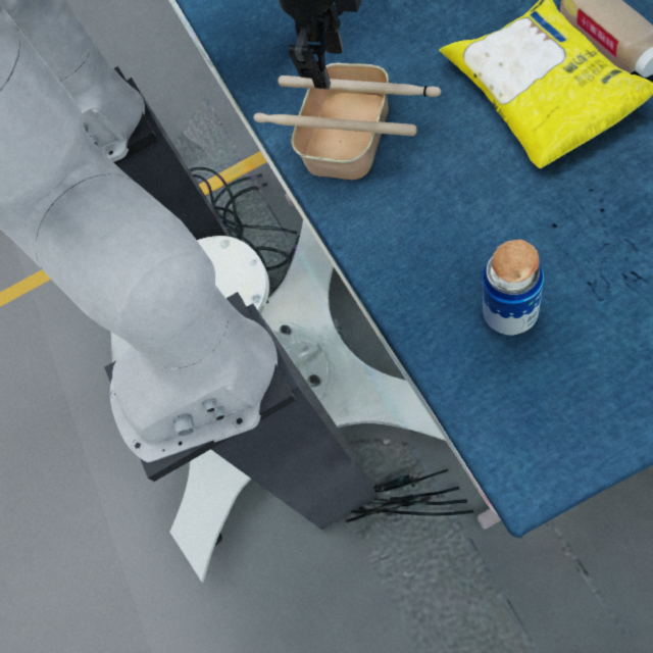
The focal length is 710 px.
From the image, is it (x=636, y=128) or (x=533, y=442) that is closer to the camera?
(x=533, y=442)

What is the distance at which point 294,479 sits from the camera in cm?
118.0

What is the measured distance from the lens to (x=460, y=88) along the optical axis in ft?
3.401

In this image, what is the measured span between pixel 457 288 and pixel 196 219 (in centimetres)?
60.7

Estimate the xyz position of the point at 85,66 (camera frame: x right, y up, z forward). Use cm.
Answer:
(-33.9, 36.5, 100.4)

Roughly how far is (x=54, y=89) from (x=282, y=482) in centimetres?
80.9

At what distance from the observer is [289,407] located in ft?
3.079

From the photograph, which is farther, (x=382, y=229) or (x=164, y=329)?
(x=382, y=229)

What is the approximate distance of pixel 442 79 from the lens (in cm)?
105.1

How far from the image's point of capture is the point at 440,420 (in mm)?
849

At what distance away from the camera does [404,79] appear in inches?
41.94

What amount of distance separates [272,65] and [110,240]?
2.259 ft

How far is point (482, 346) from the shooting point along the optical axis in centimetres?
86.9

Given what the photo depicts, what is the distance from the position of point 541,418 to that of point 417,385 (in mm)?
149

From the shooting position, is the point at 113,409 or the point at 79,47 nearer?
the point at 113,409

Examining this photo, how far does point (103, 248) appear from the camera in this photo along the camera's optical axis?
542 millimetres

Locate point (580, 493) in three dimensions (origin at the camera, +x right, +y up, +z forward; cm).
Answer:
(27.6, -18.2, 77.7)

